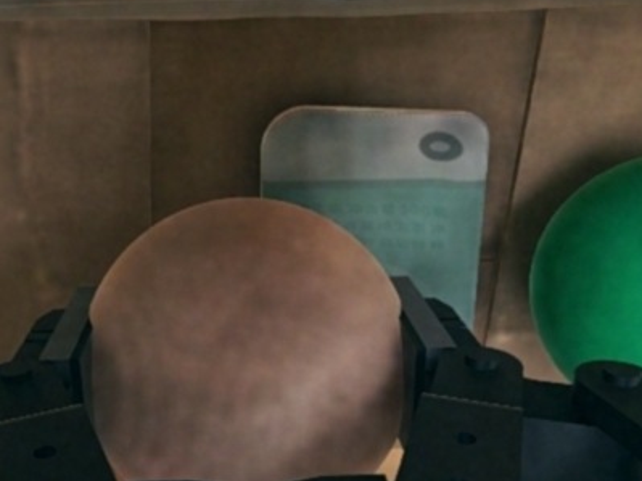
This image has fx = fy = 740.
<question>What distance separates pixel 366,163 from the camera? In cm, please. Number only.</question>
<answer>18.2</answer>
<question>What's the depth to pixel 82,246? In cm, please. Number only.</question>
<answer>18.9</answer>
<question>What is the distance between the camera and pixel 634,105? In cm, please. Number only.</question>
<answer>19.4</answer>
